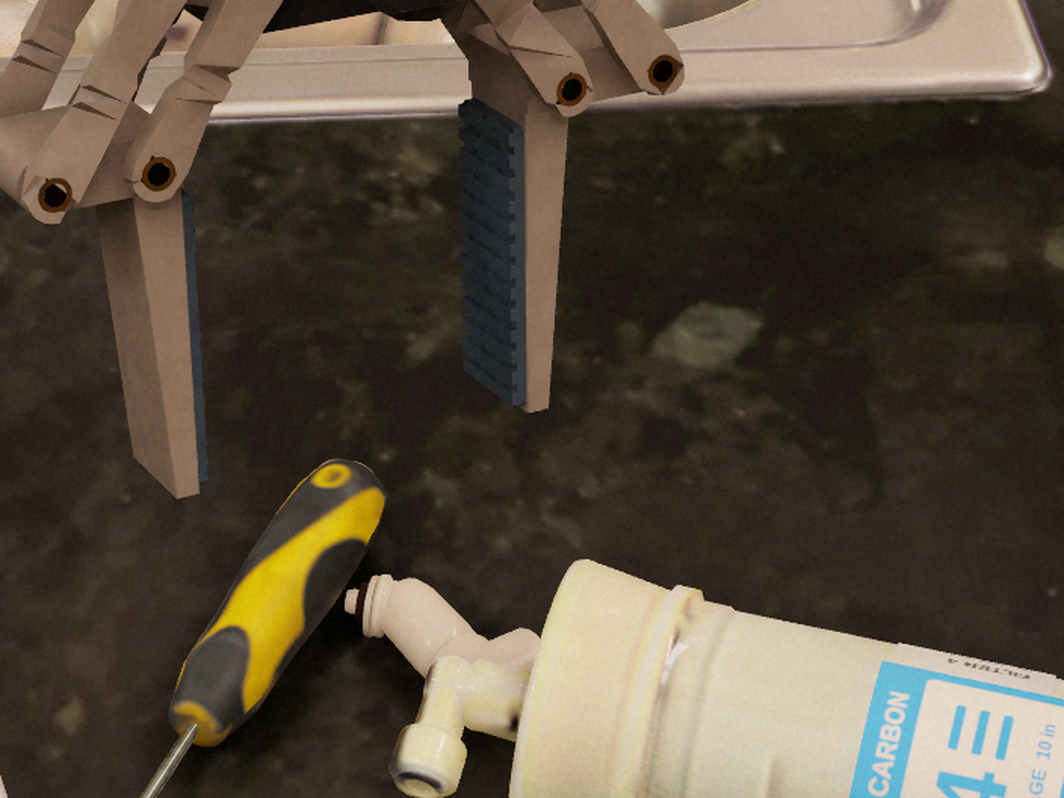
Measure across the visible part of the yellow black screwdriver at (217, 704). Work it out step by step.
True size ≈ 1.7 cm
Edges: (178, 678), (243, 722)
Size in the image = sqrt((243 - 178)^2 + (722 - 678)^2) = 78 px
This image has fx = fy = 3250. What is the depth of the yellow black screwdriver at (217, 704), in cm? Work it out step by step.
Depth = focal length * true size / size in the image = 3250 * 1.7 / 78 = 70.8 cm
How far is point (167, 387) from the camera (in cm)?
55.9
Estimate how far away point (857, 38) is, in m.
0.922
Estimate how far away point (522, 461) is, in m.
0.780
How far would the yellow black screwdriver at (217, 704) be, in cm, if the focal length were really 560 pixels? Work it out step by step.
Depth = focal length * true size / size in the image = 560 * 1.7 / 78 = 12.2 cm
